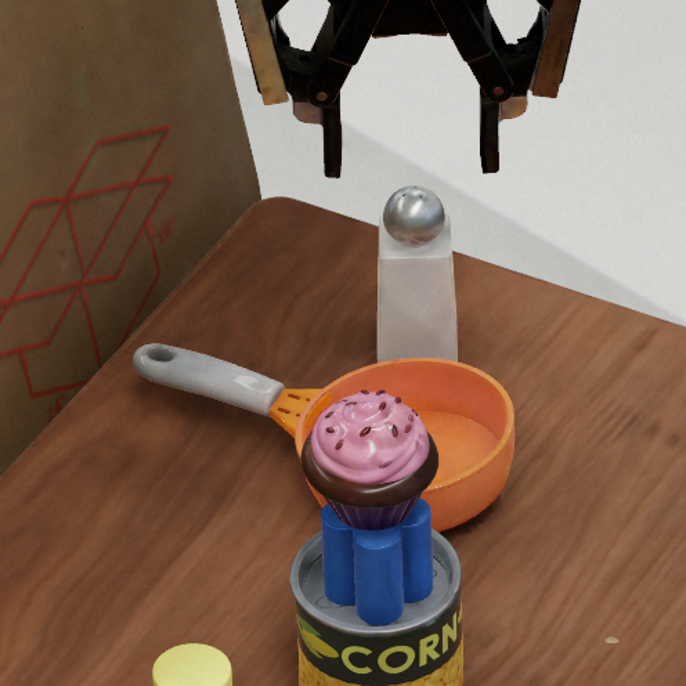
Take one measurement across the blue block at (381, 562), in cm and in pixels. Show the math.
Physical span ≈ 4.2 cm
Endpoints: (322, 565), (432, 560)
Span in the image = √((432 − 322)² + (565 − 560)²) = 110 px
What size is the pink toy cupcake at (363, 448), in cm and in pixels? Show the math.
Physical span ≈ 5.0 cm
Endpoints: (329, 407), (413, 508)
Span in the image = √((413 − 329)² + (508 − 407)²) = 131 px
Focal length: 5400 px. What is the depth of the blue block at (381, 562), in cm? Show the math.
Depth = focal length × physical span ÷ span in the image = 5400 × 4.2 ÷ 110 = 206.2 cm
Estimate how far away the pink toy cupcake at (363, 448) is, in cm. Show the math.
Depth = focal length × physical span ÷ span in the image = 5400 × 5.0 ÷ 131 = 206.1 cm
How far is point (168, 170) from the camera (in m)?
2.345
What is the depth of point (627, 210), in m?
3.557
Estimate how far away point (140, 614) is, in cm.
215.5
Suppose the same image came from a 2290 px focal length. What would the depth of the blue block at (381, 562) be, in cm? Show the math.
Depth = focal length × physical span ÷ span in the image = 2290 × 4.2 ÷ 110 = 87.4 cm
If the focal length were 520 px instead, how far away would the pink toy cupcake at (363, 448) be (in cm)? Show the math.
Depth = focal length × physical span ÷ span in the image = 520 × 5.0 ÷ 131 = 19.8 cm
